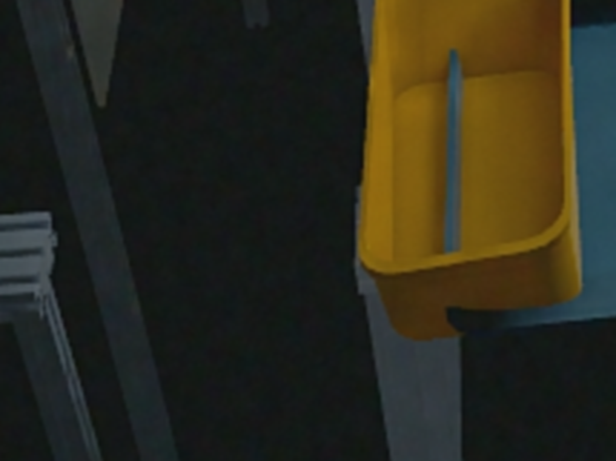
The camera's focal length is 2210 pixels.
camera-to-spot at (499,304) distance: 1.50 m.
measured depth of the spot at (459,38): 1.68 m.
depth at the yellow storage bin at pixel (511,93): 1.67 m.
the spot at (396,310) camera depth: 1.51 m.
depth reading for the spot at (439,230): 1.58 m.
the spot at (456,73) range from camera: 1.67 m.
